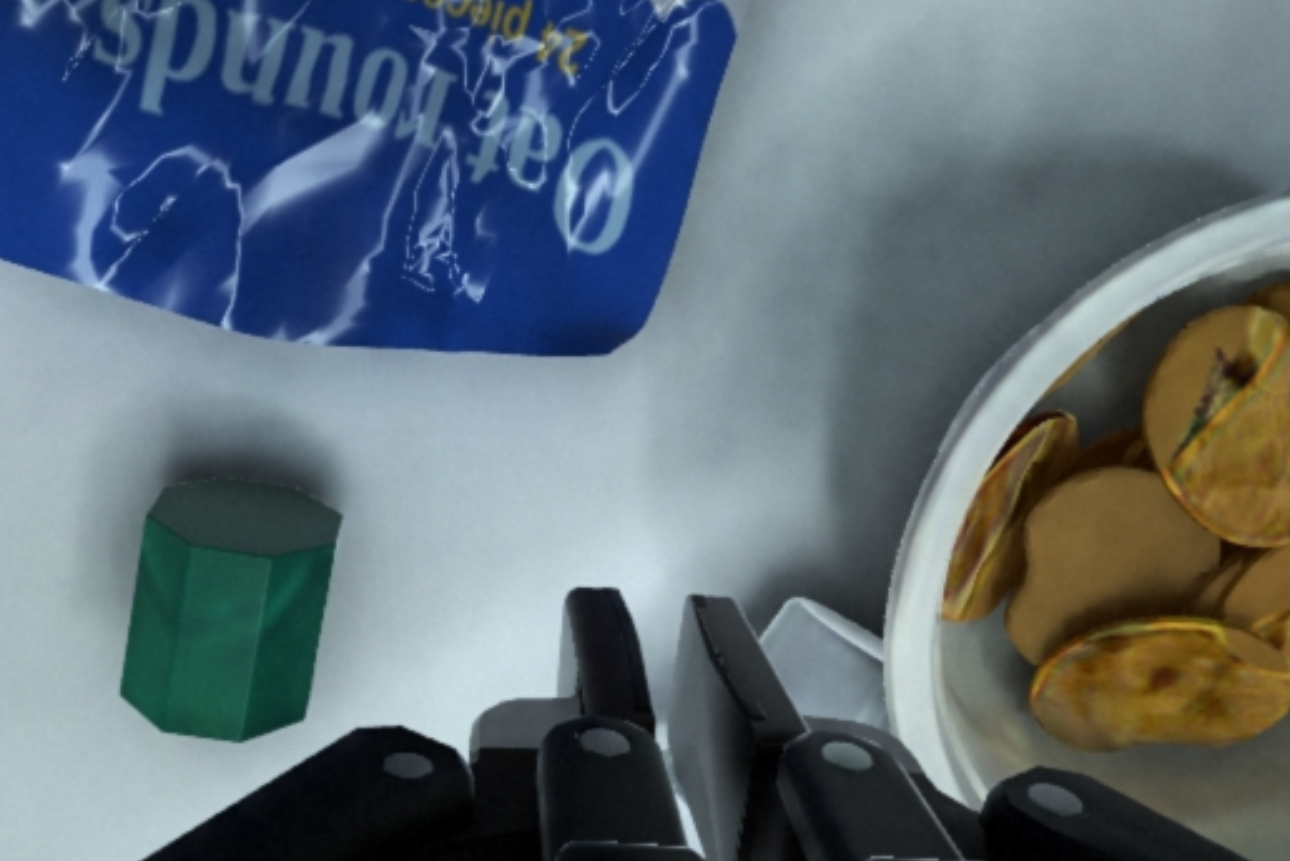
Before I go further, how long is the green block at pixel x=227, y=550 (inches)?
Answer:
2.1 in
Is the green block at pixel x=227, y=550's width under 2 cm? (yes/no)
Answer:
no
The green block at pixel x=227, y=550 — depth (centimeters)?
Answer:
23.7 cm
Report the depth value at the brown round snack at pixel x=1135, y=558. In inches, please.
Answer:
10.3 in
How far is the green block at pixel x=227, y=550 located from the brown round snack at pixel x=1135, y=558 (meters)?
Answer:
0.183 m
